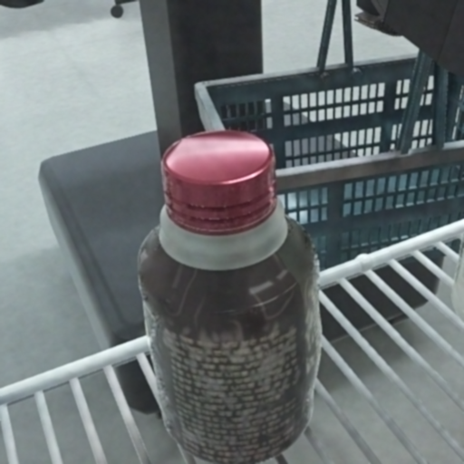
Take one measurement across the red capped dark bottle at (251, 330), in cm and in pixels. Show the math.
Actual size ≈ 6.3 cm
Edges: (146, 338), (320, 326)
Size in pixels = √((320 − 146)² + (338 − 326)²) = 174 px
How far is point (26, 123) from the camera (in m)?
1.954
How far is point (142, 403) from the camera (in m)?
0.903
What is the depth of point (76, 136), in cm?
186.4
